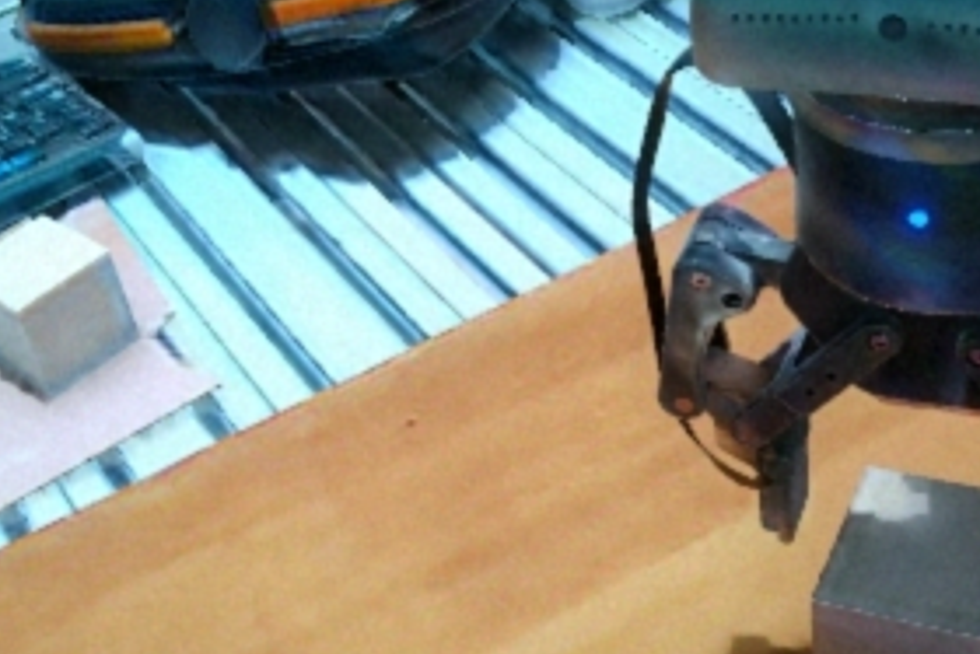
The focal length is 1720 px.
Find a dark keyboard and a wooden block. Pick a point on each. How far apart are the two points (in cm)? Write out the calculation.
Dark keyboard: pixel (19, 152), depth ~ 84.9 cm
Wooden block: pixel (57, 316), depth ~ 71.1 cm
Offset in the image plane ~ 10.8 cm
Depth offset = 84.9 - 71.1 = 13.8 cm
Distance = sqrt(offset in the image plane**2 + depth offset**2) = sqrt(10.8**2 + 13.8**2) = 17.5 cm
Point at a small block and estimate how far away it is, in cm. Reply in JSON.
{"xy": [971, 613], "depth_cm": 49.0}
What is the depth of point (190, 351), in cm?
74.1
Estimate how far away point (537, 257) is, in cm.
75.0
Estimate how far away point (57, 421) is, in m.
0.717
